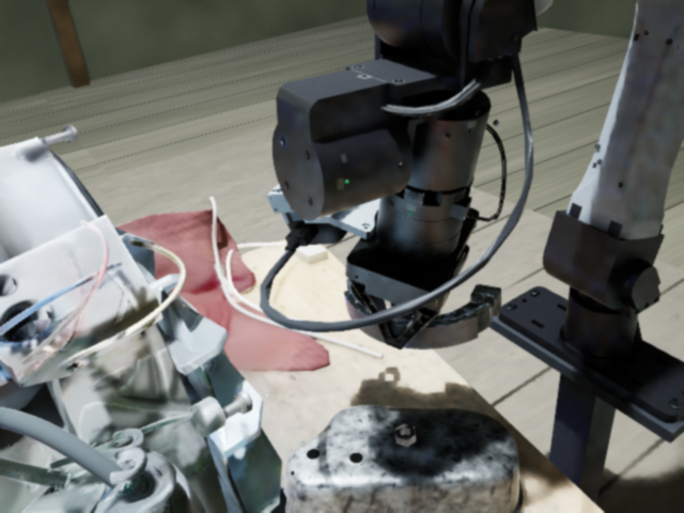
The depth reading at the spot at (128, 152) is 211.7 centimetres.
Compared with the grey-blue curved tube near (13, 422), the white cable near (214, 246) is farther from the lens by 61.3 centimetres.
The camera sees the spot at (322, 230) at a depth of 46.9 centimetres.
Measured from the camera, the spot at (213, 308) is 72.8 centimetres away.
